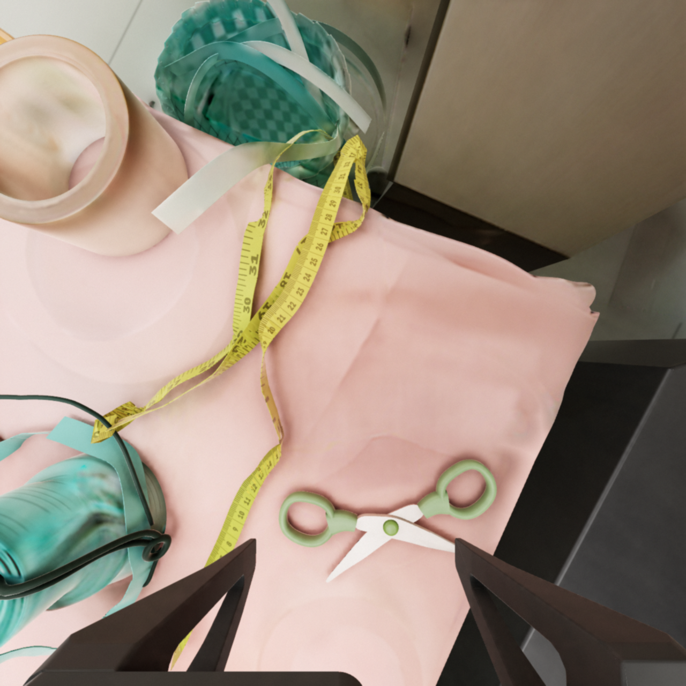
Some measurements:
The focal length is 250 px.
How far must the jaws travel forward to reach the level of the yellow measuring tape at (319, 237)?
The yellow measuring tape at (319, 237) is 2.4 centimetres ahead.

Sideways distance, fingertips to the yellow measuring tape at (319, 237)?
Roughly 2.1 centimetres to the left.

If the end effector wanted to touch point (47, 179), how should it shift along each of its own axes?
Measured from the fingertips in the gripper's own frame, point (47, 179) lies 20.5 centimetres to the left, 21.6 centimetres up and 3.5 centimetres forward.

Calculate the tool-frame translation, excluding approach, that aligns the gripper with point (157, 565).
The alignment correction needed for point (157, 565) in the tool frame is 13.6 centimetres to the left and 4.9 centimetres down.

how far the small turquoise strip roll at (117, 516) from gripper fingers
14.6 centimetres.

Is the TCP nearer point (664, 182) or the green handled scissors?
The green handled scissors are nearer.

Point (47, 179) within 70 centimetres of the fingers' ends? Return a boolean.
True

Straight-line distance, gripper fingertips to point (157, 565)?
Around 15.3 centimetres to point (157, 565).

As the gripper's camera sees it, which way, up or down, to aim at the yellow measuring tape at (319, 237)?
Nudge it up.

